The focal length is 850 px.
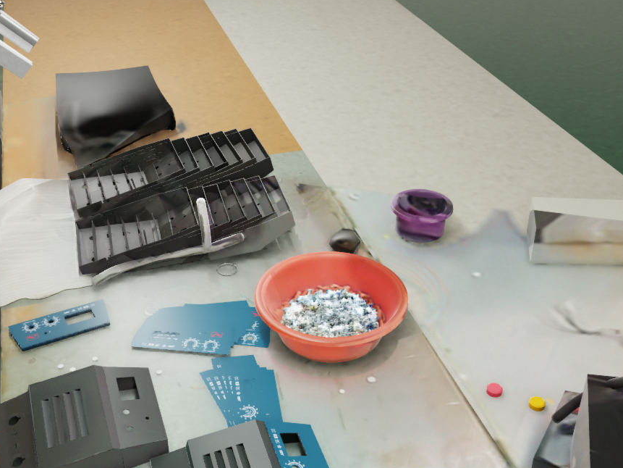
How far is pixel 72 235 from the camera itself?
149.9 centimetres

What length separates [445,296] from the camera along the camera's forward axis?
4.548 feet

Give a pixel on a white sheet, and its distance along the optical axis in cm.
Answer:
[7,253], 145.3 cm

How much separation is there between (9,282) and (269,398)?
0.511 metres

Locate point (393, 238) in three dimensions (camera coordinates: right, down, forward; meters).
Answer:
(0.147, 0.008, 1.532)

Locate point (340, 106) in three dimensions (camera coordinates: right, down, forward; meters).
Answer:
(0.069, -0.305, 2.027)

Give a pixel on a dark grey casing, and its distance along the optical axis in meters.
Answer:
(53,414), 1.090 meters

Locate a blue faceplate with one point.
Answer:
(19, 330)

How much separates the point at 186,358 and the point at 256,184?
1.373 ft

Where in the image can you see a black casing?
(242, 189)

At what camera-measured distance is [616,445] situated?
0.899m

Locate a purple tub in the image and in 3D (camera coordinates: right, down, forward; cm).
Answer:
(424, 210), at (20.9, -4.4, 157.6)

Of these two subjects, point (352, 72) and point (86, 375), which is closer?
point (86, 375)

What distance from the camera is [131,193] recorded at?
152.1 centimetres

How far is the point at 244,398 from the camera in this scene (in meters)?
1.177

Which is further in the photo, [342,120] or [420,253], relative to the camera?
[342,120]

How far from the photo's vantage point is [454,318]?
1338mm

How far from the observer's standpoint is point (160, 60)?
2273 millimetres

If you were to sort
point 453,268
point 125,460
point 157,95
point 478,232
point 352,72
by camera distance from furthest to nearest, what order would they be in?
point 352,72
point 157,95
point 478,232
point 453,268
point 125,460

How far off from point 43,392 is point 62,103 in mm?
867

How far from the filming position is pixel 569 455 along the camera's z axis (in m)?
1.045

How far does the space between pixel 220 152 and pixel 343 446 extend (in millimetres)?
700
